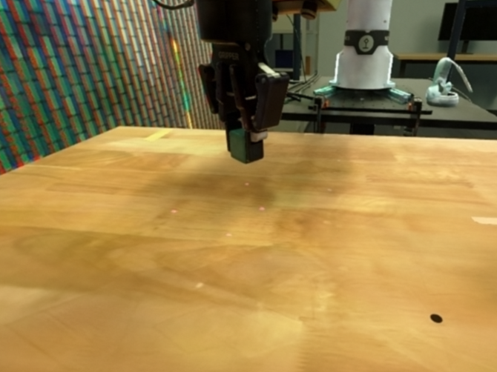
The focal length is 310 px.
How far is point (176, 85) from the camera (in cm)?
123.2
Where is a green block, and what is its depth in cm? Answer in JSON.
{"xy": [238, 144], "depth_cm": 37.5}
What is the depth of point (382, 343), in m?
0.19
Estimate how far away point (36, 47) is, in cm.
69.3
